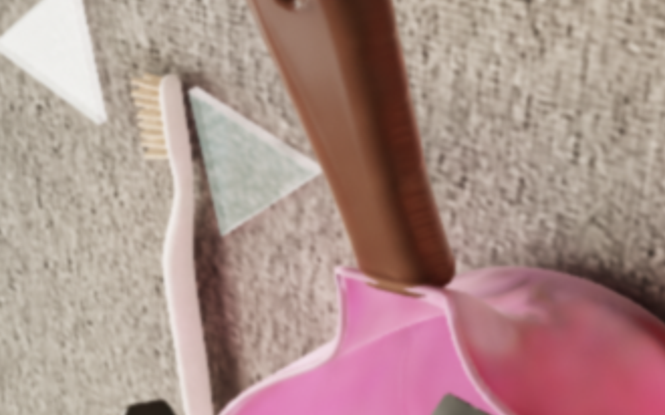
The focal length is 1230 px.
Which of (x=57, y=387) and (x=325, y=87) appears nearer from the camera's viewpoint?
(x=325, y=87)

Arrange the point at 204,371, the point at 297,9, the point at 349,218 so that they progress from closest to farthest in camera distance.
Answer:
the point at 297,9 < the point at 349,218 < the point at 204,371

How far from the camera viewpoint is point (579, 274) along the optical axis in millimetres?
385

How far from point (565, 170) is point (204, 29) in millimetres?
137

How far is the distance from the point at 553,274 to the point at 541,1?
84 mm

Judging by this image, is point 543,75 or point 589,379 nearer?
point 589,379

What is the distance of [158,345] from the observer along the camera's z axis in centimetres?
51.3

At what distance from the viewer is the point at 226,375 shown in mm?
497

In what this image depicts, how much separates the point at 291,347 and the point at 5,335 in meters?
0.168

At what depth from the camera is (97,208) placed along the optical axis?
1.634 ft

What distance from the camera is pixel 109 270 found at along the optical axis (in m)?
0.510

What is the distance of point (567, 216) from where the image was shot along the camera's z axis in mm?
379

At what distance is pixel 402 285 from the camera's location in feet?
0.942

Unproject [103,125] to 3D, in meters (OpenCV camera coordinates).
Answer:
(-0.088, -0.031, 0.476)

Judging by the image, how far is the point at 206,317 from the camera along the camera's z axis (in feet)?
1.606

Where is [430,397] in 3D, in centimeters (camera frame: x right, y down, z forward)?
(3.5, 6.7, 43.8)

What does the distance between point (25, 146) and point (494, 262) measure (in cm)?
21.2
